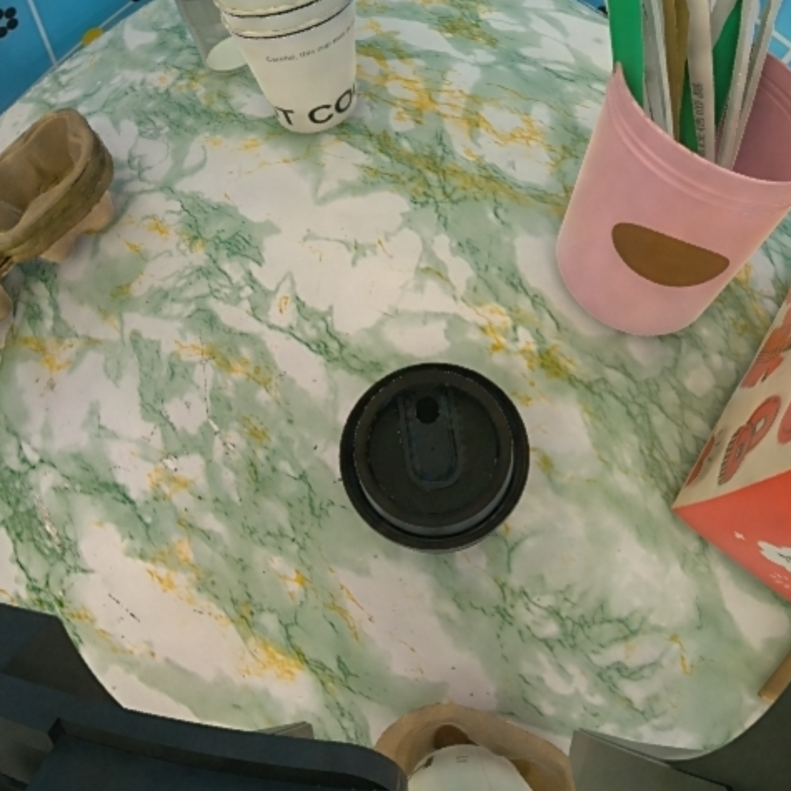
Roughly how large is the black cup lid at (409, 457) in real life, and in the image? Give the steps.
True size ≈ 8.9 cm
Endpoints: (338, 457), (529, 457)
Size in pixels = 529 - 338 = 191 px
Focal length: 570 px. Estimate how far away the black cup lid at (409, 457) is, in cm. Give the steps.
Depth = focal length × true size / size in pixels = 570 × 8.9 / 191 = 26.6 cm
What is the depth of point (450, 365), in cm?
27.1
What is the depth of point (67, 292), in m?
0.33
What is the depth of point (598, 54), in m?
0.40
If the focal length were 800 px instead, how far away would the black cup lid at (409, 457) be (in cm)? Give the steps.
Depth = focal length × true size / size in pixels = 800 × 8.9 / 191 = 37.3 cm
